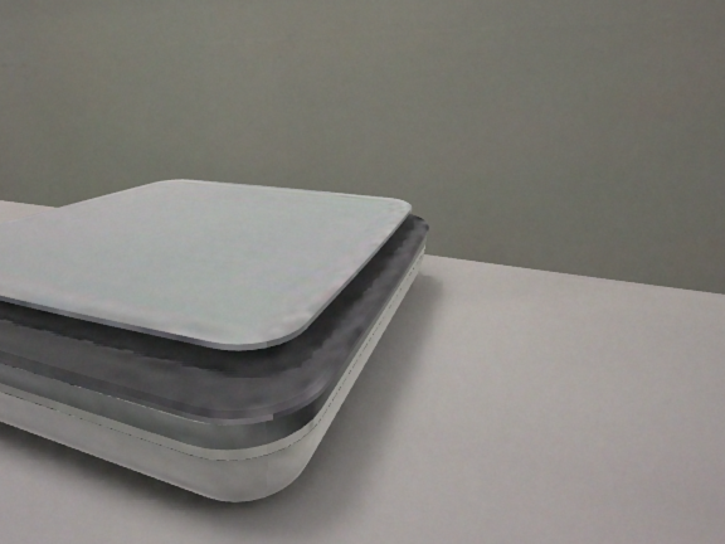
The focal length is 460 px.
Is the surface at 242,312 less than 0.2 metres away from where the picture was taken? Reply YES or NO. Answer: YES
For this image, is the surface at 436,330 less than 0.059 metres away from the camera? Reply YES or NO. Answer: NO
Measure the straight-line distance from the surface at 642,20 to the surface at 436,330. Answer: 0.79 metres
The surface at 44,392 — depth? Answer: 0.07 metres
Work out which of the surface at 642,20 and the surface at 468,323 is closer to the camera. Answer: the surface at 468,323
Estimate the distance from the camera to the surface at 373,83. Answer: 0.85 metres
